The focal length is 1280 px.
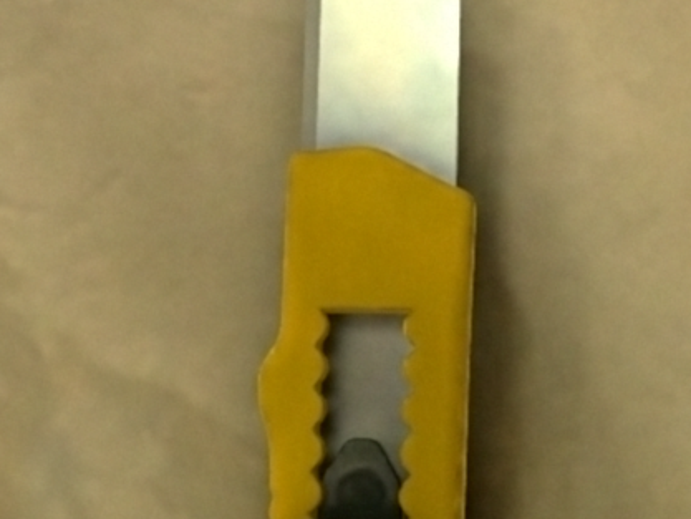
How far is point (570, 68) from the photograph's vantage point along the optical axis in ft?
0.53

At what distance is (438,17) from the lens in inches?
5.67

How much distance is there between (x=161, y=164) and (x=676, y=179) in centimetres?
6.6

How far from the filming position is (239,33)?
6.72 inches

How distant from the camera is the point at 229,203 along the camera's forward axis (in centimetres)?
16.8

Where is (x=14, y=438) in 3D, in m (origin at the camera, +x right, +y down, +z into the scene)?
(-0.042, 0.023, 0.169)

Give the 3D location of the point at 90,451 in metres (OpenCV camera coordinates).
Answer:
(-0.032, 0.025, 0.167)

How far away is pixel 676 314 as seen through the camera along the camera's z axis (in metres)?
0.16

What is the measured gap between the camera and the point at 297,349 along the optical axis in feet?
0.45

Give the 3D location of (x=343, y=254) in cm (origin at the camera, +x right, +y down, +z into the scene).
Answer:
(0.0, -0.1, 13.9)

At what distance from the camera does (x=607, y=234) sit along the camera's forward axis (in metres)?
0.16

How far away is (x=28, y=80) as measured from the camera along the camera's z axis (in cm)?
17.5

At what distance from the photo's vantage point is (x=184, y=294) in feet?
0.55
